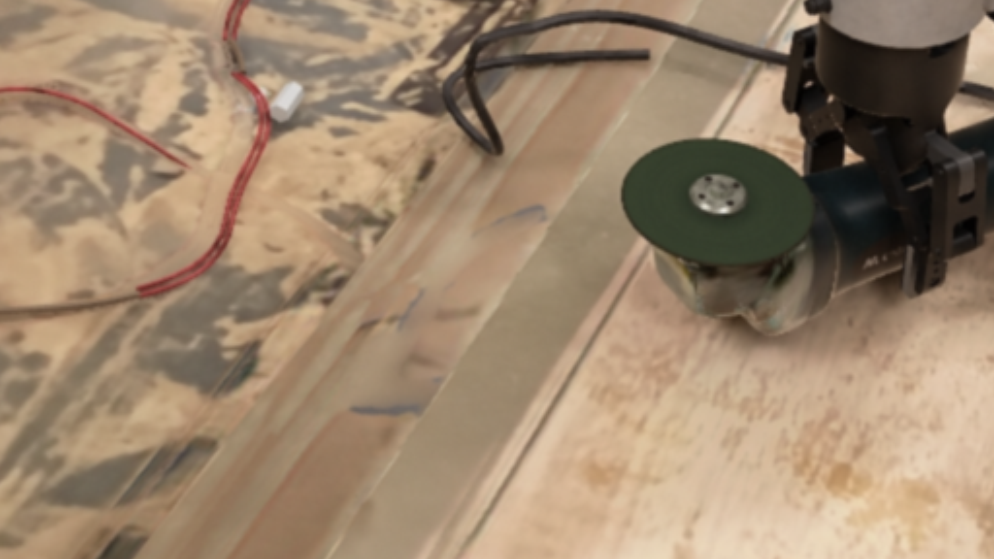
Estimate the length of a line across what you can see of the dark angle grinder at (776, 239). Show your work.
Actual size ≈ 10.4 cm
Opposite edges: (722, 139), (817, 314)
Size in pixels = √((817 − 722)² + (314 − 139)²) = 199 px
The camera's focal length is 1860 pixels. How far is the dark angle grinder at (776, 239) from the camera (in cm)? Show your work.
Depth = focal length × actual size / size in pixels = 1860 × 10.4 / 199 = 97.2 cm
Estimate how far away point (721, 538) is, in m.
0.890
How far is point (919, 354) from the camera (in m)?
0.981
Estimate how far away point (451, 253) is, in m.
1.253
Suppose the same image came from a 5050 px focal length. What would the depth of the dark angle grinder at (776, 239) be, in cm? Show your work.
Depth = focal length × actual size / size in pixels = 5050 × 10.4 / 199 = 263.9 cm
